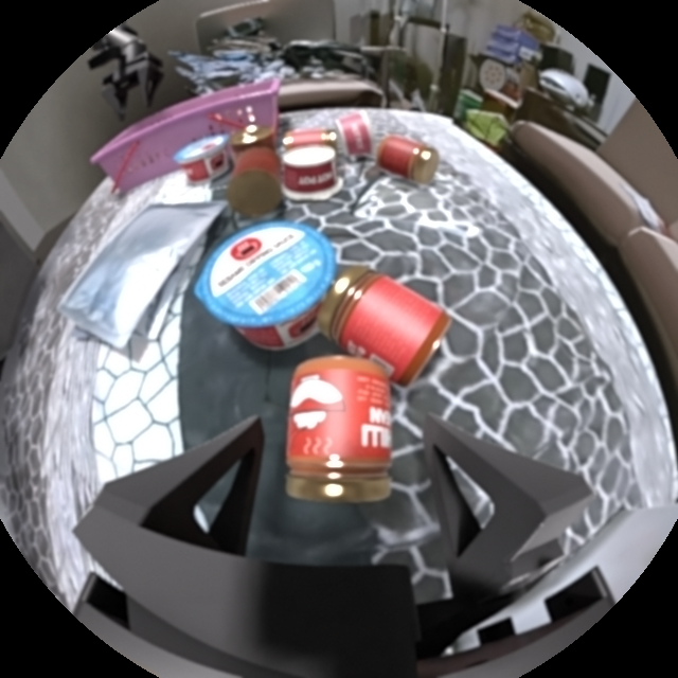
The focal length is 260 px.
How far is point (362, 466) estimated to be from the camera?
94 millimetres

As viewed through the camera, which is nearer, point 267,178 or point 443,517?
point 443,517

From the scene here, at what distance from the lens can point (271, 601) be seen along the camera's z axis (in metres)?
0.025

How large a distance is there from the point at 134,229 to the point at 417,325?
0.269 metres

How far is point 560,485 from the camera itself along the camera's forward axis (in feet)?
0.124

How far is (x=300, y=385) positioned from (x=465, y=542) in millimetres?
96

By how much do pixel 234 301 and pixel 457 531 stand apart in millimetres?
147

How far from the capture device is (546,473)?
0.147 feet

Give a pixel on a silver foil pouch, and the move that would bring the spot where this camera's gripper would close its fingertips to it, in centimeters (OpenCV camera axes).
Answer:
[129, 282], offset (-17.2, -8.6, 5.2)

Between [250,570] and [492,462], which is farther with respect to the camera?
[492,462]

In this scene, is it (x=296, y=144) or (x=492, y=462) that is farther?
(x=296, y=144)

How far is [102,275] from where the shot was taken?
16.3 cm

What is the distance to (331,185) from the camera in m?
0.246

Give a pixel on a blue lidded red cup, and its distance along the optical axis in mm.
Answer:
(289, 289), 134 mm

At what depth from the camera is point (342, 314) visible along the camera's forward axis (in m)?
0.135

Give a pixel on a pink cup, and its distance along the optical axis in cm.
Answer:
[356,130], 25.7 cm

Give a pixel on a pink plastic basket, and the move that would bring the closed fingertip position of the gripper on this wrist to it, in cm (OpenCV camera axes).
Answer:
[176, 131], offset (-25.0, -35.5, 14.7)

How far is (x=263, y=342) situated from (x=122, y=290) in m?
0.135

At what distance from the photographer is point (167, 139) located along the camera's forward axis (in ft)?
0.872

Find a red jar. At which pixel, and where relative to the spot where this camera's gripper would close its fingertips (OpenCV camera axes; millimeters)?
[371,325], offset (14, -46, 14)

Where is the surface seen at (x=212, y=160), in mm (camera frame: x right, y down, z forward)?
(-168, -236, 266)

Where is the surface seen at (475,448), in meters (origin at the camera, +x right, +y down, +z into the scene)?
(0.041, 0.033, 0.067)
